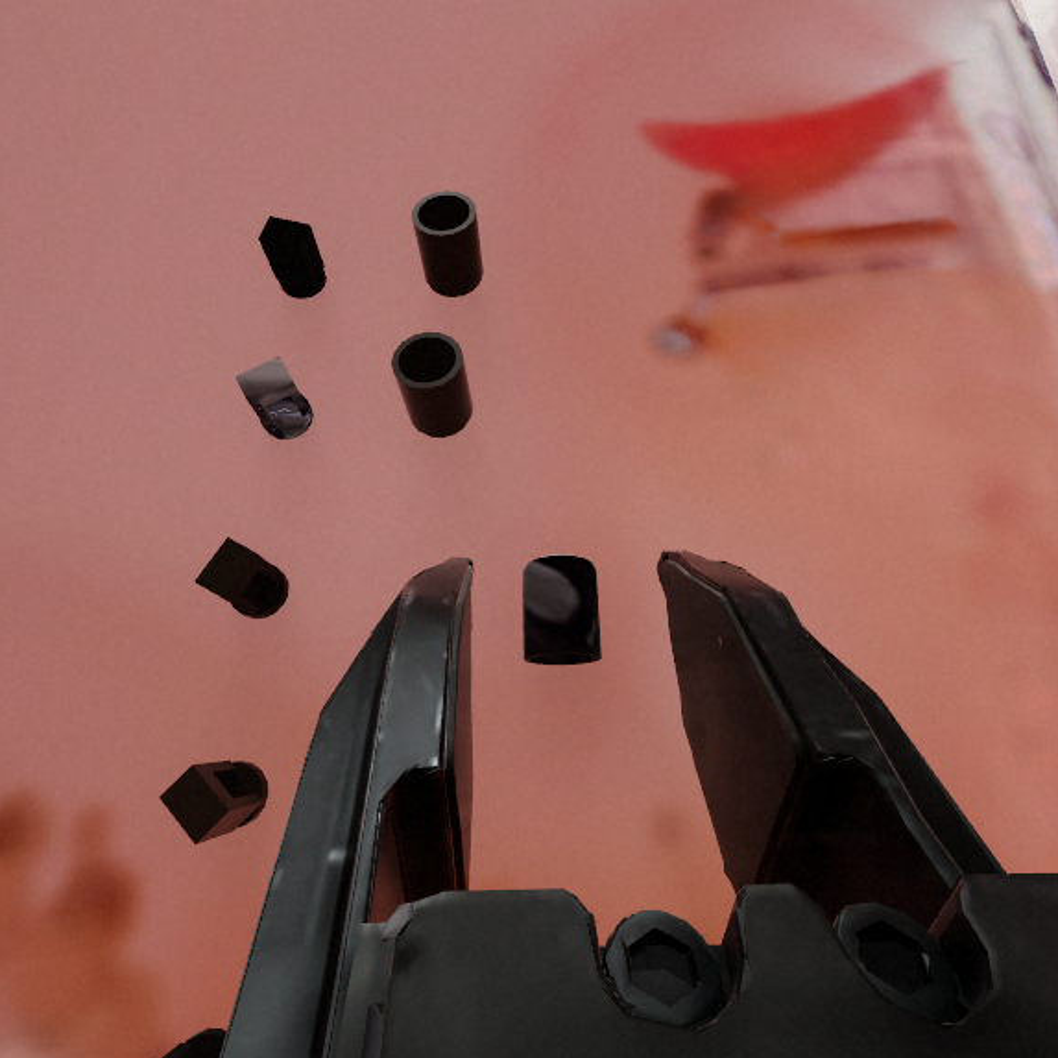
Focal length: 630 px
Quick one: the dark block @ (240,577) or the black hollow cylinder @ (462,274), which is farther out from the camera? The farther one is the black hollow cylinder.
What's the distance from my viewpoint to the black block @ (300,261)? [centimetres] The depth is 14.8 centimetres.
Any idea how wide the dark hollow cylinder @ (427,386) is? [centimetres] 1.4 centimetres, roughly.
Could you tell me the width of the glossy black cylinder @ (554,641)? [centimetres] About 1.4 centimetres across.
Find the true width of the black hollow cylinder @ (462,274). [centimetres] It's about 1.4 centimetres across.
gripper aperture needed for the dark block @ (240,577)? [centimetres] 1.0 centimetres
